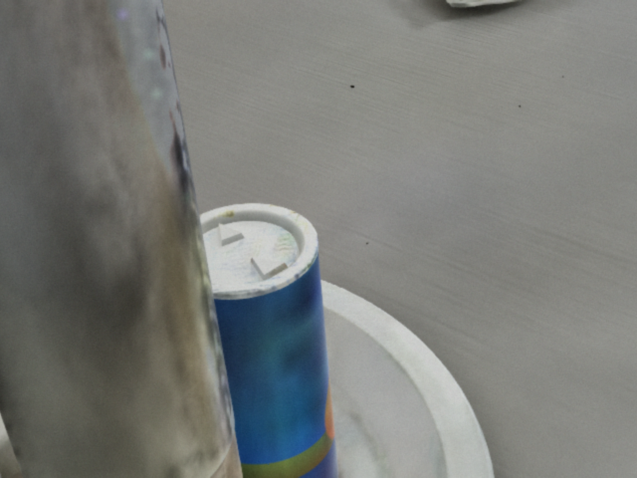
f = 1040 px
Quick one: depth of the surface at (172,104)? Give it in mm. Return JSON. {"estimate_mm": 190}
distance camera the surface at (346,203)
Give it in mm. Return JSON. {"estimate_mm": 450}
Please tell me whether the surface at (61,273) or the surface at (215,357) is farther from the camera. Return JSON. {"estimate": "surface at (215,357)"}
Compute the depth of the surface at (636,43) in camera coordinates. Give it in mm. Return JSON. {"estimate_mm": 555}
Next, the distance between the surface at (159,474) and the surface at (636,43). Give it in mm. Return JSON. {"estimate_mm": 421}
